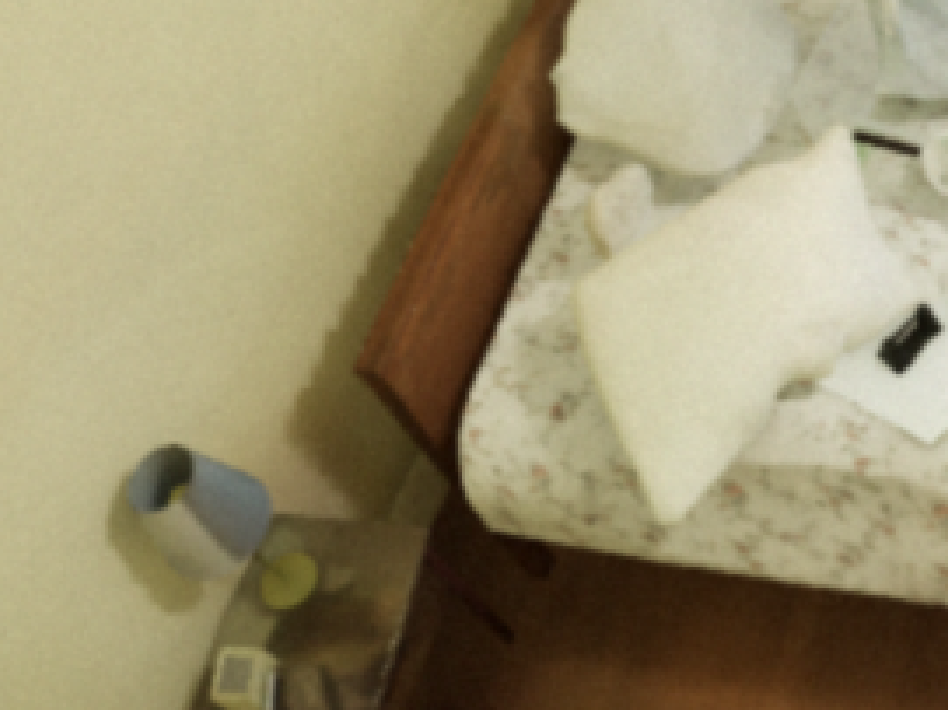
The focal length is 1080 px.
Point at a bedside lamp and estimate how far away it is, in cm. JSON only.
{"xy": [225, 505], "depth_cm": 176.4}
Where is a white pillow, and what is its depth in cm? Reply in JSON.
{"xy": [694, 22], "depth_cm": 214.5}
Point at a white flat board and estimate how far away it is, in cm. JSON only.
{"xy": [890, 393], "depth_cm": 173.1}
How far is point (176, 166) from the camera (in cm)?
179.7
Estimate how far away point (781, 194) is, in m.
1.75
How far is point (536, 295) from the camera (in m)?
2.13
